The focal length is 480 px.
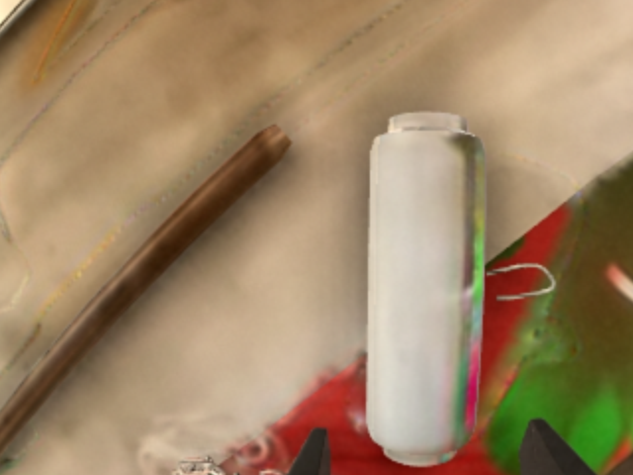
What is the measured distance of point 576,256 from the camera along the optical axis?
0.380ft

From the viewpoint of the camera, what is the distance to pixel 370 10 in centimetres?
11.4

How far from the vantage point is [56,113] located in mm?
116

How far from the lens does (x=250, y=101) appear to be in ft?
0.379

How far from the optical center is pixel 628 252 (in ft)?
0.379

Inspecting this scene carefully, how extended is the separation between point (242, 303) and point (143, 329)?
2.8 centimetres

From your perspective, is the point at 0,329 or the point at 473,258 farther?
the point at 0,329

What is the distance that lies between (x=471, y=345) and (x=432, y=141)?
42 millimetres

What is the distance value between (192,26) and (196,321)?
2.98 inches

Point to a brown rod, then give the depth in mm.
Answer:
[88,333], 109 mm

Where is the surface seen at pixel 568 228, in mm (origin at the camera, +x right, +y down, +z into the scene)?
(67, -3, 116)

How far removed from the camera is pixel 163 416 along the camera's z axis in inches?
4.64

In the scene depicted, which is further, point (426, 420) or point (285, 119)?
point (285, 119)

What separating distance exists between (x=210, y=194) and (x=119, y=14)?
0.060 metres

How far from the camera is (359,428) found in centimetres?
11.8

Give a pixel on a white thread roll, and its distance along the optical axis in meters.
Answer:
[434, 373], 0.091 meters

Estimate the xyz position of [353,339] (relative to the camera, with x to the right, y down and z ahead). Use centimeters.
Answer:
(0.9, 2.5, 11.6)

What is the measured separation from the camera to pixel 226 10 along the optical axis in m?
0.115
